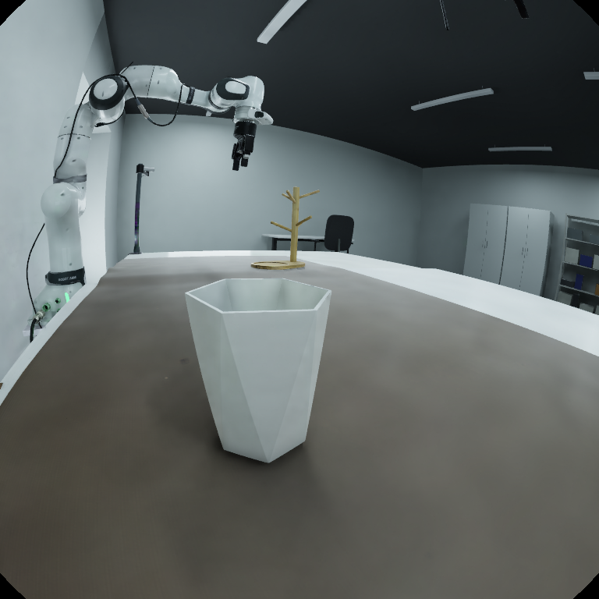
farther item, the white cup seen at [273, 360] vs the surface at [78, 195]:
The surface at [78, 195].
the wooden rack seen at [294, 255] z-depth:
1017 millimetres.
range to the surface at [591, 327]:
456 millimetres.
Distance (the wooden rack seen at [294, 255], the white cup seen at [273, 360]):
906 millimetres.
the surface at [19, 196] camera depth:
780 millimetres.
